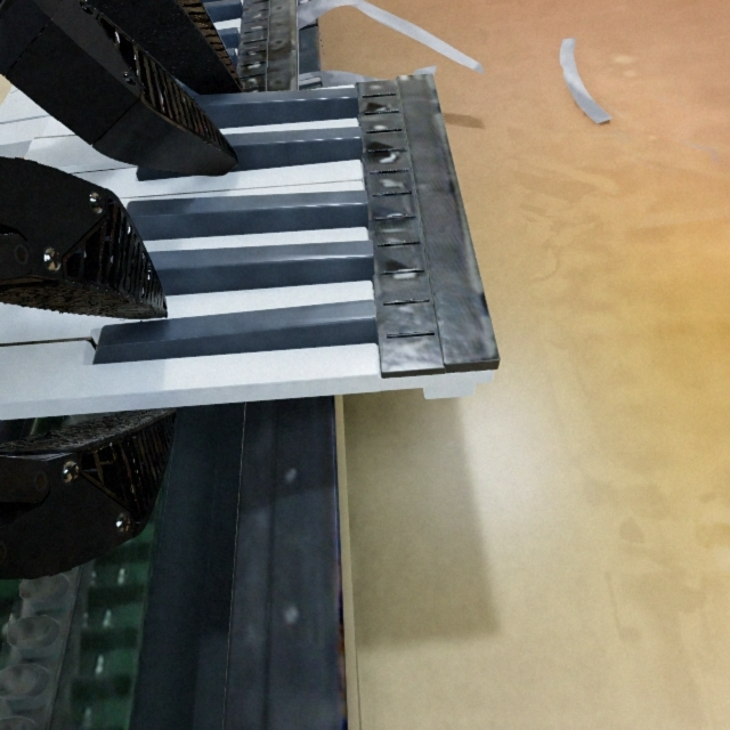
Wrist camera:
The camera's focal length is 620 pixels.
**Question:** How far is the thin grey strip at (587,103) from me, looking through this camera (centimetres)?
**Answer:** ~40.7 cm

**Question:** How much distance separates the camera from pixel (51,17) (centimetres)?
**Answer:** ~17.9 cm

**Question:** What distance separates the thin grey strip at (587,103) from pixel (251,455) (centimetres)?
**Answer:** ~33.3 cm

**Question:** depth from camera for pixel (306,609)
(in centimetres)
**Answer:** ~17.8 cm

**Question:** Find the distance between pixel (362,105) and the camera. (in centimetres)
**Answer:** ~27.3 cm

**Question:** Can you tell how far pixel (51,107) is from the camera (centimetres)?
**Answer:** ~19.9 cm

